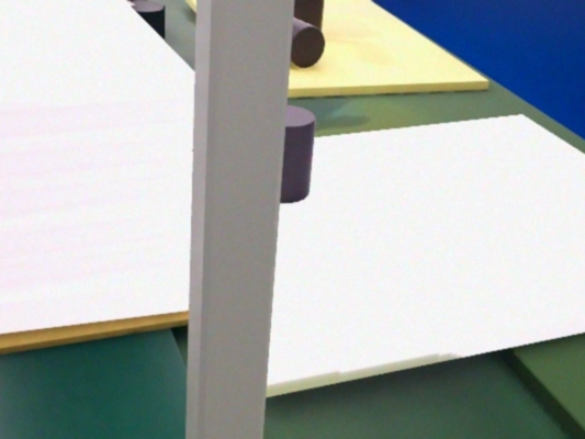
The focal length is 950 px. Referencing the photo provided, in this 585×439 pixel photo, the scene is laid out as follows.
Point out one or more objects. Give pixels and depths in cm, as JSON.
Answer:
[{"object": "white panel", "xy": [89, 292], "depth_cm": 89.4}]

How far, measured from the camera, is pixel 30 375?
2.772 feet

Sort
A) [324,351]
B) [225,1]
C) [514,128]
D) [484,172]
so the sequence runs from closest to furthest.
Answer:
[225,1] < [324,351] < [484,172] < [514,128]

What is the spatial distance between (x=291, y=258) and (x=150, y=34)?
0.911 ft

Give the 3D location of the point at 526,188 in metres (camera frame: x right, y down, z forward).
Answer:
(0.302, -0.040, 1.228)

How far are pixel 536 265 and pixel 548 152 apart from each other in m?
0.346

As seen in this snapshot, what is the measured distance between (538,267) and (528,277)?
2.8cm

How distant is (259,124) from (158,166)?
1.570ft

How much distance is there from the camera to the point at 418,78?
162.0cm

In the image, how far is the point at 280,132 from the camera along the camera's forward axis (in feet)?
1.380

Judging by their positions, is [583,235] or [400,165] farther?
[400,165]

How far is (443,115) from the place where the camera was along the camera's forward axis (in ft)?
4.965

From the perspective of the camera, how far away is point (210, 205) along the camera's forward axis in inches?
16.81

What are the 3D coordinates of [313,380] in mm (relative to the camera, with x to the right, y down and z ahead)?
(19, 144, 853)

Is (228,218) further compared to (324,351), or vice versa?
(324,351)

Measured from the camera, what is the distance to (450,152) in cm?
131.9

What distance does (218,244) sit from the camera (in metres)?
0.436

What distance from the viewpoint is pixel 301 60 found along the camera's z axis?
1.612 metres
